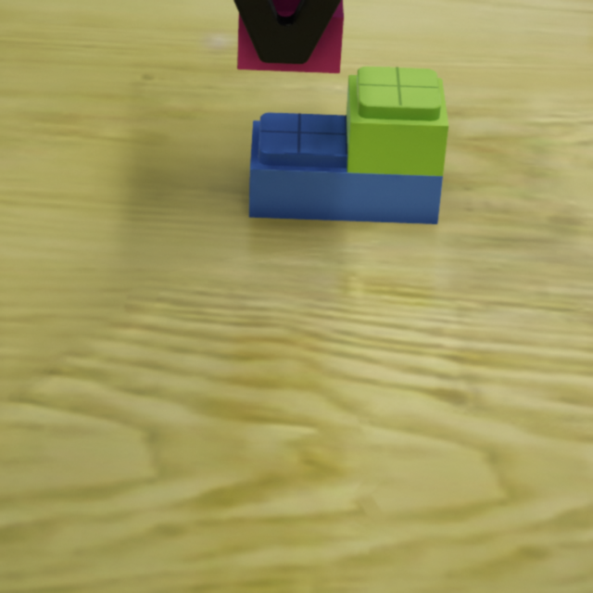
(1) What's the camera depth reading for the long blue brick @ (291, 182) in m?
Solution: 0.511
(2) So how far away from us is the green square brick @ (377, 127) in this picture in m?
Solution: 0.498
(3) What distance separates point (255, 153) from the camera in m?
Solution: 0.516
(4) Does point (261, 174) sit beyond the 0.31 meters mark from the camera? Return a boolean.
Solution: True
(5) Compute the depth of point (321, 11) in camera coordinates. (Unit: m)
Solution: 0.457
